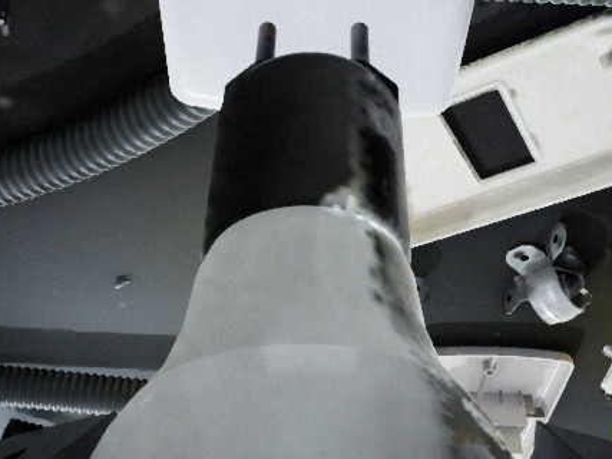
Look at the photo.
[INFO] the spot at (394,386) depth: 9.6 centimetres
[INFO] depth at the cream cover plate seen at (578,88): 28.7 centimetres
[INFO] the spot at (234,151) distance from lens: 13.9 centimetres
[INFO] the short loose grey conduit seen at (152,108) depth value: 27.8 centimetres
